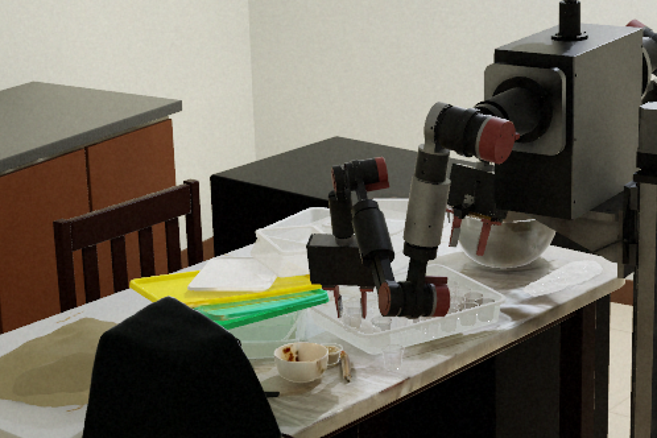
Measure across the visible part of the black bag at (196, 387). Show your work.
Real size ≈ 30.8 cm
Edges: (92, 368), (267, 400)
Apparent size = √((267 - 92)² + (400 - 368)²) = 178 px
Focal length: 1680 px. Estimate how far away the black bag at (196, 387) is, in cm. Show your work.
Depth = focal length · real size / apparent size = 1680 · 30.8 / 178 = 290.7 cm
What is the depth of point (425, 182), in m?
2.832
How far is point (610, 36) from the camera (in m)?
3.076
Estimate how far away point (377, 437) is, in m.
4.291
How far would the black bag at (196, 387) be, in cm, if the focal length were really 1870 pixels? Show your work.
Depth = focal length · real size / apparent size = 1870 · 30.8 / 178 = 323.6 cm
